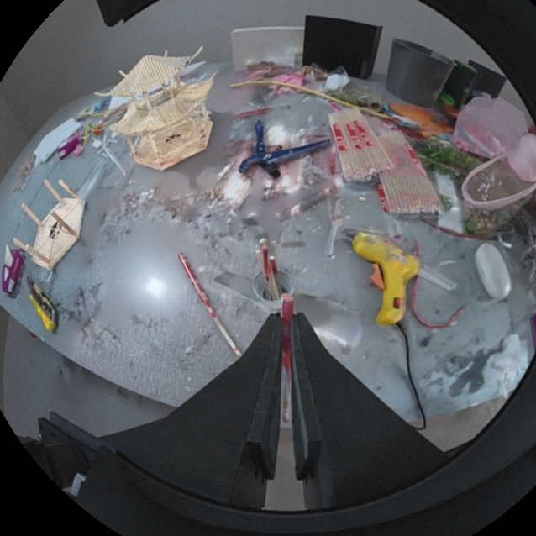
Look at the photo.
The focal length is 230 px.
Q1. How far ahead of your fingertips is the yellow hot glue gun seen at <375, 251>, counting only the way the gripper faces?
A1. 200 millimetres

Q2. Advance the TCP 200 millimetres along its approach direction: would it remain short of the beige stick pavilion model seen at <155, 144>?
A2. Yep

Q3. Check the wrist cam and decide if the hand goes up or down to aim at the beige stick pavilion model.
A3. Up

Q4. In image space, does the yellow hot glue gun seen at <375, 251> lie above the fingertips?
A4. Yep

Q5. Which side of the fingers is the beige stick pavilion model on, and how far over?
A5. Left 255 millimetres

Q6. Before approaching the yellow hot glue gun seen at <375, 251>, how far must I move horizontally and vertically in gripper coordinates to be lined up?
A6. Right 117 millimetres and down 73 millimetres

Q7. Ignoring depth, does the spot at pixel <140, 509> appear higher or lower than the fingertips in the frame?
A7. Lower

